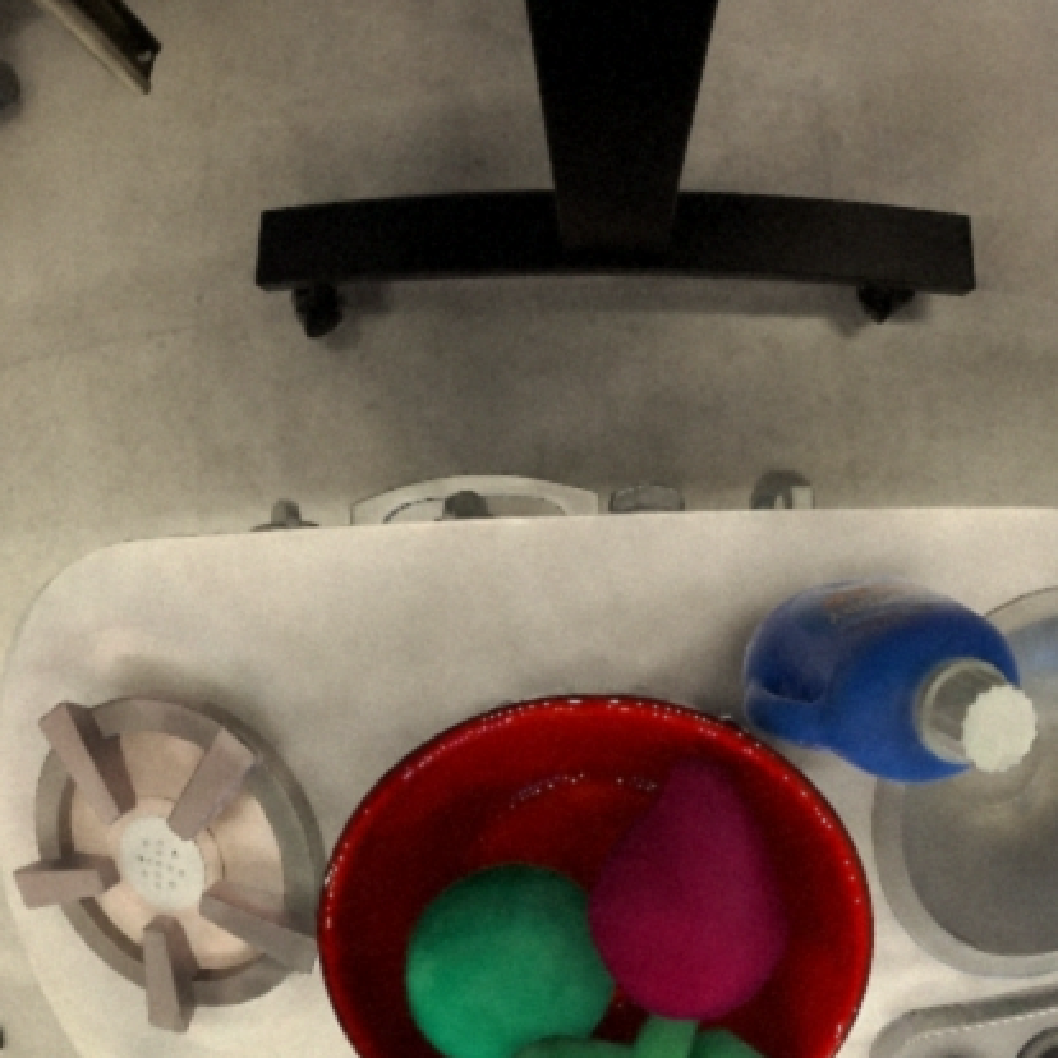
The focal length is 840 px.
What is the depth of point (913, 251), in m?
0.618
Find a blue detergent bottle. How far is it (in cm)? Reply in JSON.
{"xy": [875, 668], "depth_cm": 19.0}
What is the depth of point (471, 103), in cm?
68.4
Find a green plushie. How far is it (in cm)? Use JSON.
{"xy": [491, 1000], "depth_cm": 21.1}
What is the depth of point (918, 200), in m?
0.690
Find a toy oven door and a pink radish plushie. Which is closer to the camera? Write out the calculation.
Toy oven door: pixel (420, 491), depth ~ 39.7 cm
Pink radish plushie: pixel (686, 957), depth ~ 20.7 cm
Depths: 20.7 < 39.7
Closer: pink radish plushie
